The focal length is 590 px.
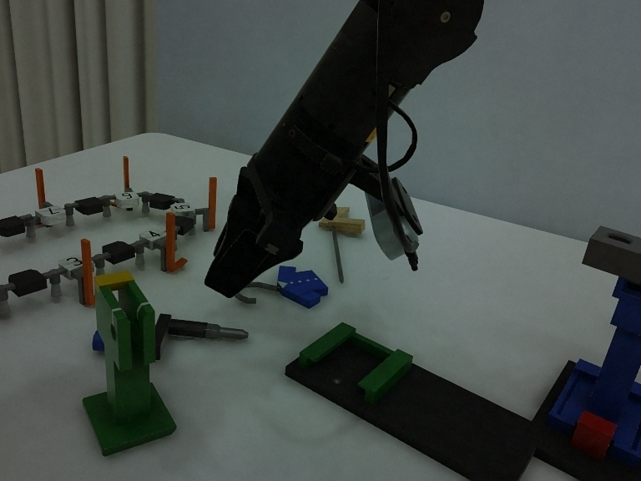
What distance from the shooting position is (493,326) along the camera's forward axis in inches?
20.05

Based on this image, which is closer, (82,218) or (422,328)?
(422,328)

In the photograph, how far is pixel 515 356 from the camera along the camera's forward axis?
472mm

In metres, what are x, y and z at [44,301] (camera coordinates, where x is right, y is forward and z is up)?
(-0.219, 0.471, -0.049)

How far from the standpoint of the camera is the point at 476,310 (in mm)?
532

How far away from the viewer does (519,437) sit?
14.78 inches

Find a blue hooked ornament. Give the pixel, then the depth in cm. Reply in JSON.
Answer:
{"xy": [297, 286], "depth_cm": 51.8}

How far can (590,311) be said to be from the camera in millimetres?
551

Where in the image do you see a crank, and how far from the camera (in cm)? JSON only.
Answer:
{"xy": [167, 324], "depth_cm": 43.7}

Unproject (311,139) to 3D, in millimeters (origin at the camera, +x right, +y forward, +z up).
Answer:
(-5, 363, 62)

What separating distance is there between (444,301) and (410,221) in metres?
0.169

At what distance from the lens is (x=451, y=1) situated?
1.058 feet

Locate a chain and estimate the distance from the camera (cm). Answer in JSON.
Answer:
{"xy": [17, 281], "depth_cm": 44.4}

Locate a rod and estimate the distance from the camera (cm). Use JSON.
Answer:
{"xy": [340, 225], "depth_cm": 64.3}

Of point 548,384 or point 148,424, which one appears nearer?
point 148,424

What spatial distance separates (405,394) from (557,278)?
0.934 ft

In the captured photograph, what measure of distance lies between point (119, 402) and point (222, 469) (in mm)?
71

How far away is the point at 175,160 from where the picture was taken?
2.661ft

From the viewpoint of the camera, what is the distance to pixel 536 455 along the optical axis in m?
0.372

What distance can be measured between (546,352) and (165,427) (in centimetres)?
30.4

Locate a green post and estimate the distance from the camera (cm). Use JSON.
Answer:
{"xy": [127, 396], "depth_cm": 34.5}

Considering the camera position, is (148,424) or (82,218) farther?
(82,218)
